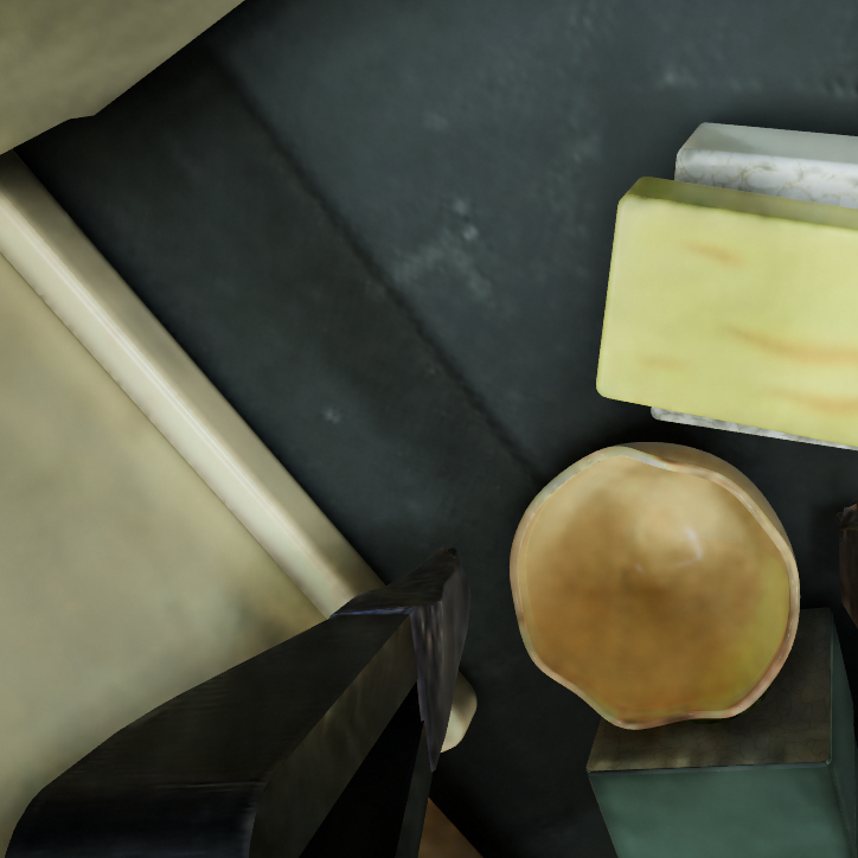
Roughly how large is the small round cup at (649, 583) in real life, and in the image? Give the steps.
True span ≈ 4.3 cm
Edge pixels: (514, 602), (796, 564)
Span in the image = sqrt((796 - 514)^2 + (602 - 564)^2) = 285 px
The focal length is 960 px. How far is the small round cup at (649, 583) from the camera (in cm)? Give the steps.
Distance from the camera = focal length * true span / span in the image = 960 * 4.3 / 285 = 14.5 cm
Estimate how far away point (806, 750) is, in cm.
13.4
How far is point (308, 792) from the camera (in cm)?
8.7
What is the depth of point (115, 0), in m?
0.110
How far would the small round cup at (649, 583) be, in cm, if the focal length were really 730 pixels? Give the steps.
Distance from the camera = focal length * true span / span in the image = 730 * 4.3 / 285 = 11.0 cm
